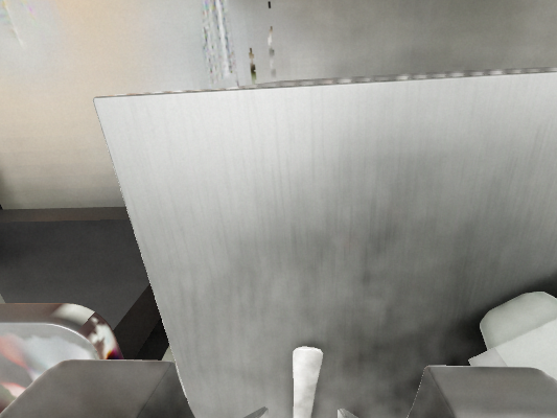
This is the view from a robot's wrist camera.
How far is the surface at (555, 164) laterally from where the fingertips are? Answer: It comes to 0.105 meters right.
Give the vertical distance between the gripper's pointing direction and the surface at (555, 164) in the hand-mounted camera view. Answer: 0.111 meters up.
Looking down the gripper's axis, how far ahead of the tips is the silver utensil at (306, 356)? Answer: About 0.037 meters, forward only.
